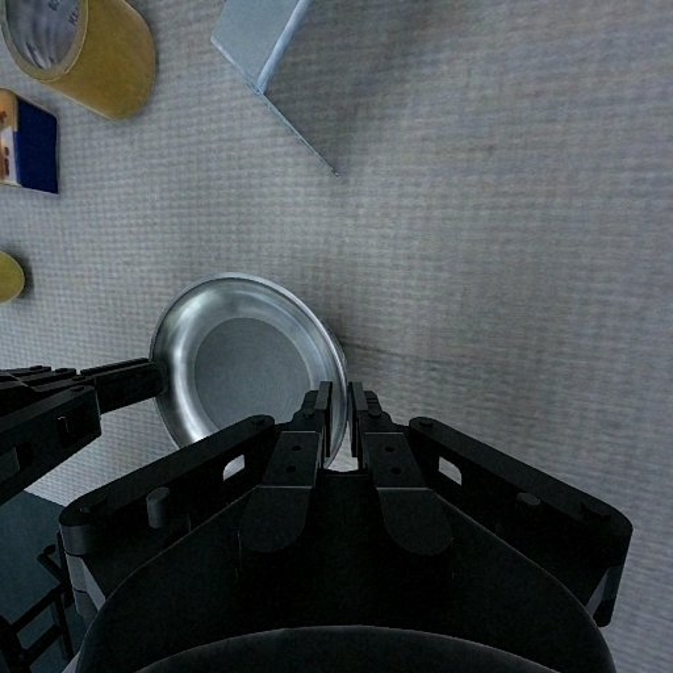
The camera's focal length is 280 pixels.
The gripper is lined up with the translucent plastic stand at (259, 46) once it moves 3.8 centimetres to the left and 17.0 centimetres up.
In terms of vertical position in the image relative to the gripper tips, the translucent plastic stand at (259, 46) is further up.
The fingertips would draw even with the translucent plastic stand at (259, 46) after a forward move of 1.6 centimetres.
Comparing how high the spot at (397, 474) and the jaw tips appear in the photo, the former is lower.
